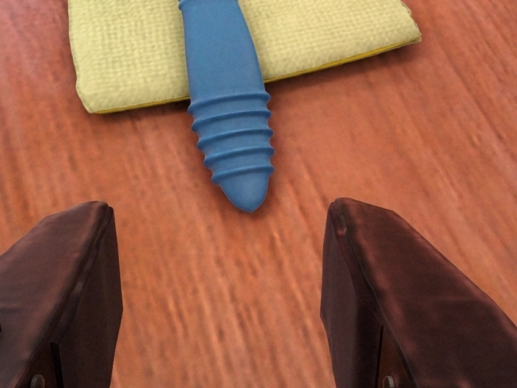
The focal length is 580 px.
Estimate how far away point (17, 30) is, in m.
0.20
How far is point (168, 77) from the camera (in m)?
0.18
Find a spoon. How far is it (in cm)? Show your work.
Location: (238, 154)
Endpoints: (186, 68), (255, 50)
Apparent span = sqrt((255 - 186)^2 + (68 - 50)^2) = 71 px
True span ≈ 2.1 cm
Distance = focal length * true span / apparent span = 580 * 2.1 / 71 = 17.2 cm
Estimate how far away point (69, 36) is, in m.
0.19
